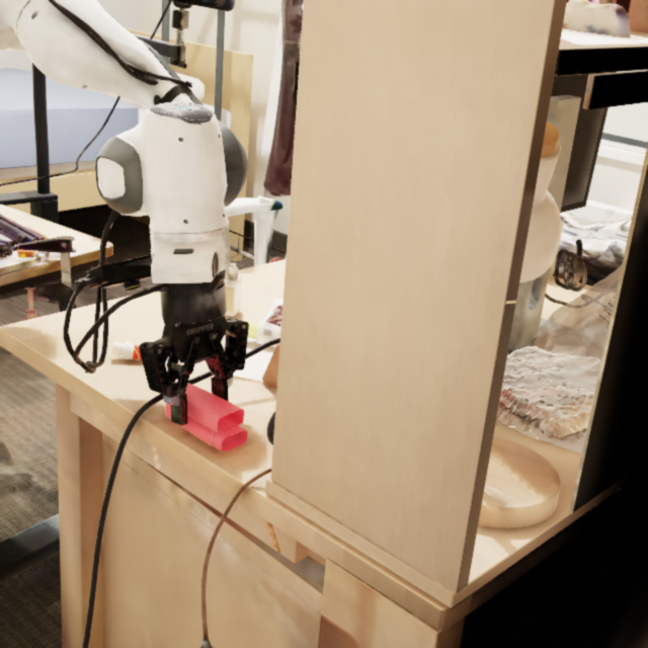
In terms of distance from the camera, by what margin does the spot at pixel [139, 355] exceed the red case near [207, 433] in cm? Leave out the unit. 19.2
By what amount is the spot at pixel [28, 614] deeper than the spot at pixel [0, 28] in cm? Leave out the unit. 67.8
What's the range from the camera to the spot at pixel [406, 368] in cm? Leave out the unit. 83.1
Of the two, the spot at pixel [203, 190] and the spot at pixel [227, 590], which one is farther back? spot at pixel [227, 590]
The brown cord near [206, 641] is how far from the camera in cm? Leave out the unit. 102.6
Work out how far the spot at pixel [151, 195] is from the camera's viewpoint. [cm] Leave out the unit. 101.6
